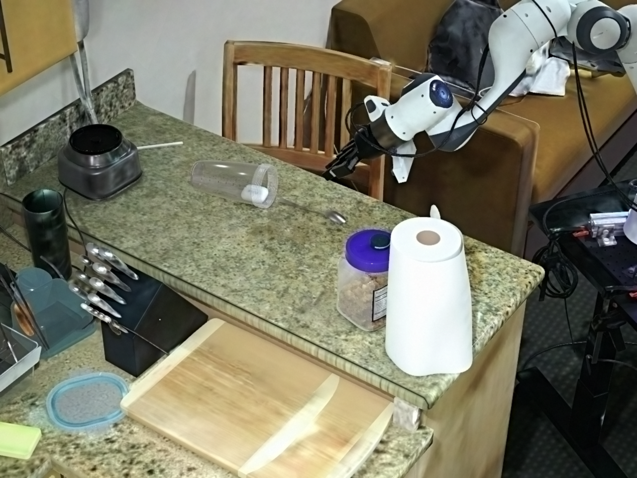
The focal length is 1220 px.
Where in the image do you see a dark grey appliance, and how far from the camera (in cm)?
(105,170), 283.0 cm

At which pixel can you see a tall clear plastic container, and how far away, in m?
(217, 177), 2.827 m

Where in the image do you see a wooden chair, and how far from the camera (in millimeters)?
(266, 52), 3325 millimeters

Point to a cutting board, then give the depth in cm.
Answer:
(238,415), 245.4 cm

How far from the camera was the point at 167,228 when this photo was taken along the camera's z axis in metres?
2.789

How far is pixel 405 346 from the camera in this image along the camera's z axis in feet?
7.833

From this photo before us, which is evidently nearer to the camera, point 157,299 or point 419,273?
point 419,273

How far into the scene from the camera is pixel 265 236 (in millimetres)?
2766

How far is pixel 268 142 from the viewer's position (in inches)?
136.66

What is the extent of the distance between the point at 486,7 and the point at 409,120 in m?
1.735

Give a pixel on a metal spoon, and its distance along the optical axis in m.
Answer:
[328, 214], 2.810 m

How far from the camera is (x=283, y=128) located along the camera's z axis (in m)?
3.439

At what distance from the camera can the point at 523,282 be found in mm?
2644

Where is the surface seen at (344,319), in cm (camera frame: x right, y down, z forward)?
(5.3, 16.7, 254.7)

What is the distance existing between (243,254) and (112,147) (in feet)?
1.368

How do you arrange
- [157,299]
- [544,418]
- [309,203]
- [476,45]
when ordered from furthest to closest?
1. [476,45]
2. [544,418]
3. [309,203]
4. [157,299]

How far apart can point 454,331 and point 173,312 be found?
59.3 centimetres

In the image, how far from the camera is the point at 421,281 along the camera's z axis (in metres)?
2.273

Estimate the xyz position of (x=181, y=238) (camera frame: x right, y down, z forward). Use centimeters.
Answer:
(-30.9, -0.1, 275.9)

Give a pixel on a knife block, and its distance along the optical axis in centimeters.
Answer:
(164,318), 253.0 centimeters

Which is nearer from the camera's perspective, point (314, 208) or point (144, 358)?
point (144, 358)

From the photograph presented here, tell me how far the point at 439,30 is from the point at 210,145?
1336 millimetres

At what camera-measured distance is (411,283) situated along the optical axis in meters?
2.287
